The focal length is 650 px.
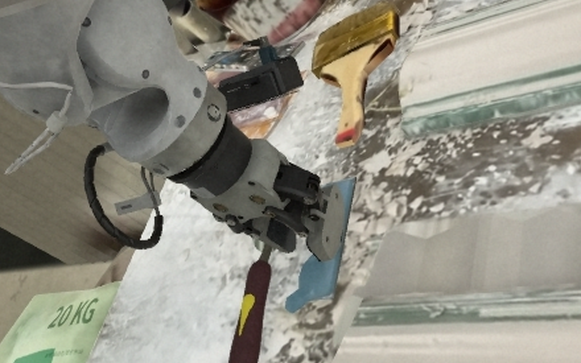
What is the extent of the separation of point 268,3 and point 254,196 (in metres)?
0.351

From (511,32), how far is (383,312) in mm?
245

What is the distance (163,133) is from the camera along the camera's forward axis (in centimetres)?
41.6

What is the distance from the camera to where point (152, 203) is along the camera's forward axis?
0.506 meters

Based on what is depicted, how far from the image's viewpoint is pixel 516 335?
0.393 m

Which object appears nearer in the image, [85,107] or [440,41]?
[85,107]

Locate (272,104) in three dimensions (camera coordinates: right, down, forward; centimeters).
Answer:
(-2.0, -8.4, 72.3)

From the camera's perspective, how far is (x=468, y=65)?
1.754 feet

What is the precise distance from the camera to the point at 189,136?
427mm

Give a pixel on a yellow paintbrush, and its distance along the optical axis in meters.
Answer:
[361, 50], 0.668 meters

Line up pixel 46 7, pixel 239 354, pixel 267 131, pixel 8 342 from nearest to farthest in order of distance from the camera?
pixel 46 7
pixel 239 354
pixel 267 131
pixel 8 342

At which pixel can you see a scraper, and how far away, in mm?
(243, 349), 532 mm

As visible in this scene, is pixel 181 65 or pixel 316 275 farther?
pixel 316 275

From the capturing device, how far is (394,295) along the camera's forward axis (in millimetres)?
476

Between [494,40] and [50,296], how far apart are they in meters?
1.536

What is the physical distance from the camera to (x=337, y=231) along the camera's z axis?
531 mm

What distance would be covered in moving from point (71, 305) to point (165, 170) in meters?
1.304

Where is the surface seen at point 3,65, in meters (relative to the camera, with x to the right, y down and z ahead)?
(-0.154, -0.062, 0.355)

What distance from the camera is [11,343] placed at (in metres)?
1.685
